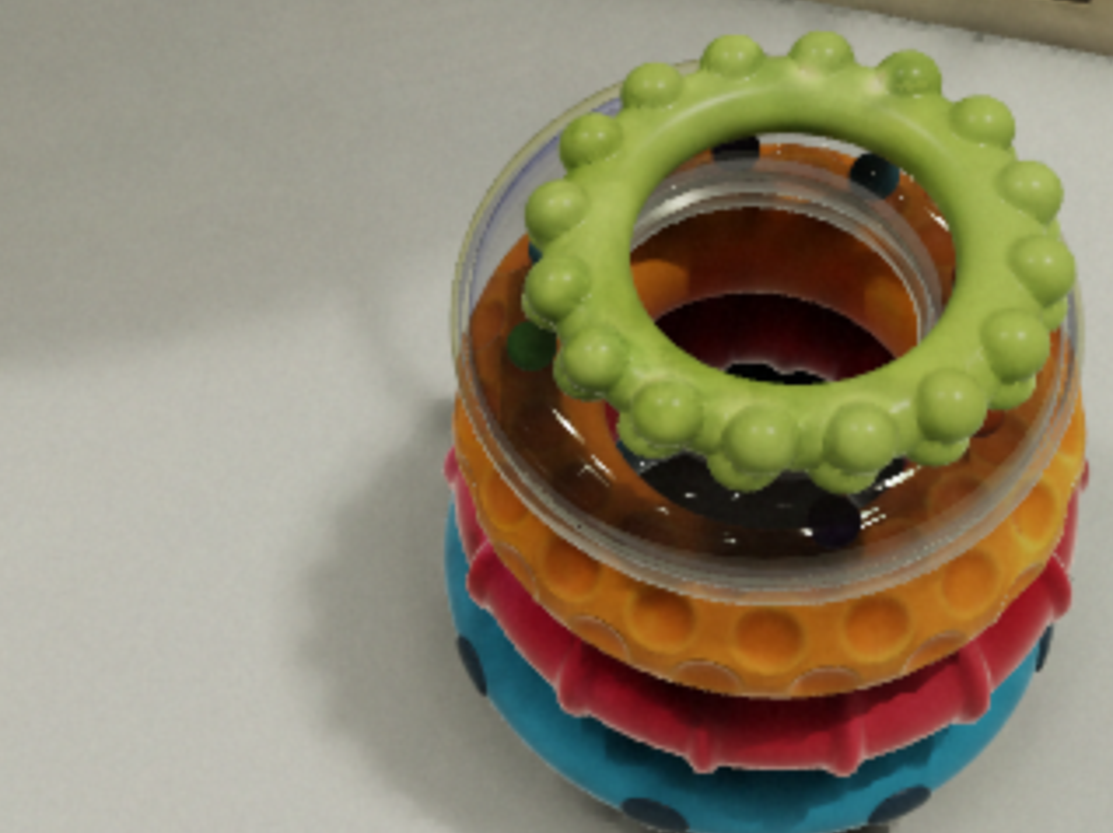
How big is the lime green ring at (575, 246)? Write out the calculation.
Real size: about 6.5 cm
Edge pixels: (543, 252), (1077, 270)
Apparent size = sqrt((1077 - 543)^2 + (270 - 252)^2) = 534 px
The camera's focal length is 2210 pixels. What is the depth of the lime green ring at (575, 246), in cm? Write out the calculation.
Depth = focal length * real size / apparent size = 2210 * 6.5 / 534 = 26.9 cm
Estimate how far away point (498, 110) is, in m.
0.44
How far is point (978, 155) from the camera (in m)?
0.28
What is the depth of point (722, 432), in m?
0.27
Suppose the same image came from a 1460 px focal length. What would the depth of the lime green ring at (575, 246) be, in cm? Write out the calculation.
Depth = focal length * real size / apparent size = 1460 * 6.5 / 534 = 17.8 cm
